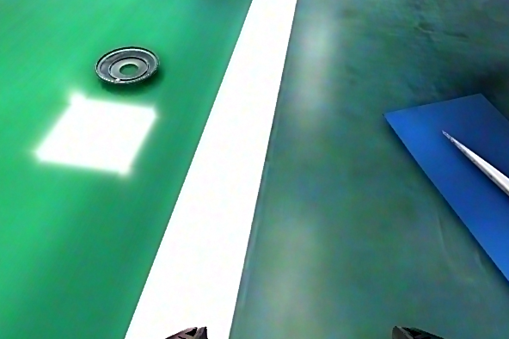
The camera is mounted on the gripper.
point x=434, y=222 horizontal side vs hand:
Right
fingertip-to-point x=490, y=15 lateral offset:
Right 8.3 inches
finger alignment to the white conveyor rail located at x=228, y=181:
Left 1.3 inches and up 1.3 inches
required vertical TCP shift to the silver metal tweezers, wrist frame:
Up 1.2 inches
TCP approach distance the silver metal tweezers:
3.3 inches
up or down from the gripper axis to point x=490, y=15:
Up
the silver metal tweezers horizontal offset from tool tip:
Right 4.9 inches
